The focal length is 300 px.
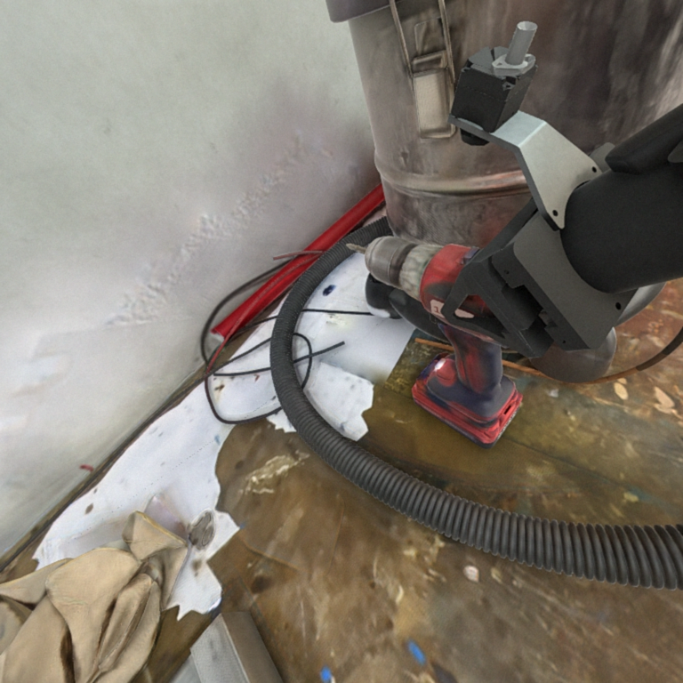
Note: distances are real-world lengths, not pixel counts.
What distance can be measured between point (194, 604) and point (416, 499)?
0.291m

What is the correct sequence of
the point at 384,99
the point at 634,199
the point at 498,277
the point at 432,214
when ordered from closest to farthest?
the point at 634,199 < the point at 498,277 < the point at 384,99 < the point at 432,214

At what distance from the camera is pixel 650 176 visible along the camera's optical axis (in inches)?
4.32

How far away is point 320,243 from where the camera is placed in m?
0.714

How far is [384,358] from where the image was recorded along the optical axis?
0.481 meters

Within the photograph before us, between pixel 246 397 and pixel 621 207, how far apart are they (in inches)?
20.23

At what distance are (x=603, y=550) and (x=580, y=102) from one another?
323 millimetres

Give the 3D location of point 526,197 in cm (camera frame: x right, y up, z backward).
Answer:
(15.6, 12.2, -25.3)

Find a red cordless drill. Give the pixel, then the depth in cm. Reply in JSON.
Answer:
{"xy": [475, 368], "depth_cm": 28.7}

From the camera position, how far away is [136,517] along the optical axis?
0.379 metres

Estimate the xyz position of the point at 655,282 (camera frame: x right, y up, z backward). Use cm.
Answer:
(13.7, 2.6, -13.0)

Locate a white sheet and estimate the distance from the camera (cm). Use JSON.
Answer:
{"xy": [162, 467], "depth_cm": 48.7}

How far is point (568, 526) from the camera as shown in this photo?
251 mm

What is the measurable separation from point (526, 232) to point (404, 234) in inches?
9.84

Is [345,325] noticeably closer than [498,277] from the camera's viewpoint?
No

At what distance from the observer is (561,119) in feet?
0.682

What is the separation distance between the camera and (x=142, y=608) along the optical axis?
335 millimetres

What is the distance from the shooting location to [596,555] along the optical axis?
8.94 inches

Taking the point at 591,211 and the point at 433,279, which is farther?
the point at 433,279
